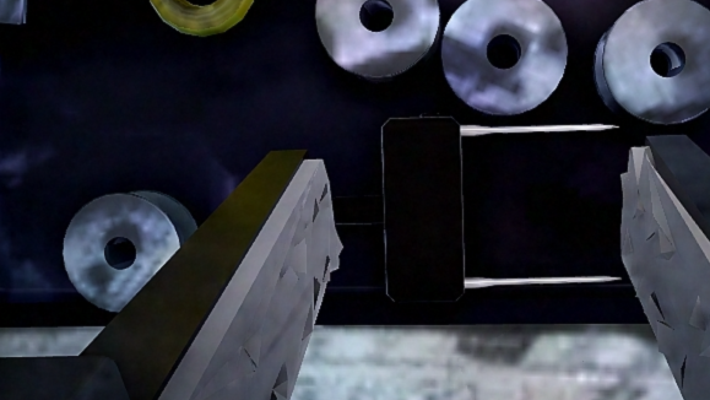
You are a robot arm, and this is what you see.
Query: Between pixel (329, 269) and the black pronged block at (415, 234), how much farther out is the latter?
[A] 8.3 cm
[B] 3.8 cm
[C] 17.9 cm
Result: B
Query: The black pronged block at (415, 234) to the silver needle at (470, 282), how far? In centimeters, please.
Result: 1.4 cm
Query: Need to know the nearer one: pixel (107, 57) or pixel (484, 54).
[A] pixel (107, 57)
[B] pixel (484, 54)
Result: B
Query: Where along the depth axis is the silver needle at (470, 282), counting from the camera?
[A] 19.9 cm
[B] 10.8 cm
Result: B
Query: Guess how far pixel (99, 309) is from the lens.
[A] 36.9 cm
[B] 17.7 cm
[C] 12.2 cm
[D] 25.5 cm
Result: C
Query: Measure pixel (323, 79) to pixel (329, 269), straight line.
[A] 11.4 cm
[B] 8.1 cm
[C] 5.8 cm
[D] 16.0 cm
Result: C
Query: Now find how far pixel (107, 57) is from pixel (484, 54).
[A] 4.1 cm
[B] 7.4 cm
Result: B
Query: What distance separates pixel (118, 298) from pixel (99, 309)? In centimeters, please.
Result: 0.8 cm
